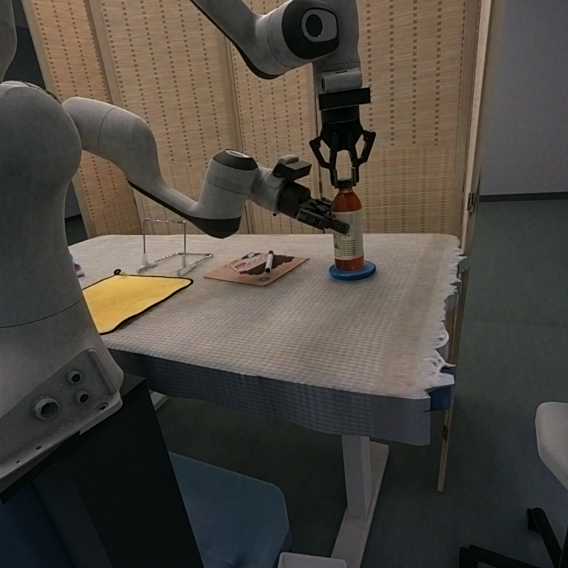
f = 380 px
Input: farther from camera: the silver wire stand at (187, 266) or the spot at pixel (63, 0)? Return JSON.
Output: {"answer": "spot at pixel (63, 0)"}
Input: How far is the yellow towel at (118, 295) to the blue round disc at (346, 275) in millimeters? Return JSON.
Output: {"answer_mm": 530}
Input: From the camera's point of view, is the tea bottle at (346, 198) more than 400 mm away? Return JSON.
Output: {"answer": true}
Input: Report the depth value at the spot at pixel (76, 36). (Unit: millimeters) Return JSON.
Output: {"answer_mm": 1615}
